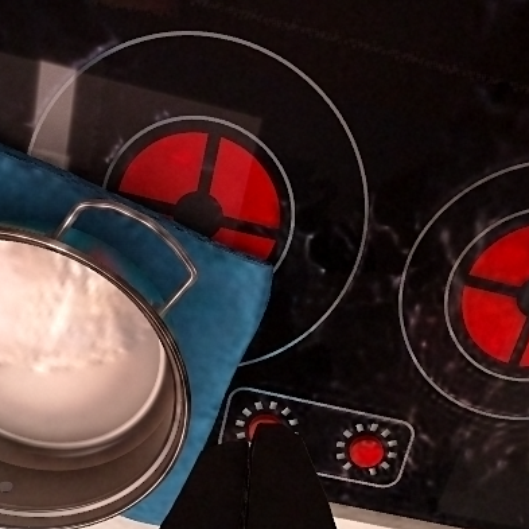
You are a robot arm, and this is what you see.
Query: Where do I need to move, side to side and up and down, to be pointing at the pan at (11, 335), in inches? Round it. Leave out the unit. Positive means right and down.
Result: (-3, -1)
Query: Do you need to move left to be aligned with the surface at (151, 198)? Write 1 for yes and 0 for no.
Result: 1
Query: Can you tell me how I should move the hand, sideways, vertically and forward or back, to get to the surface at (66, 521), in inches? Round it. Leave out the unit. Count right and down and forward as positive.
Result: (-2, 1, 1)
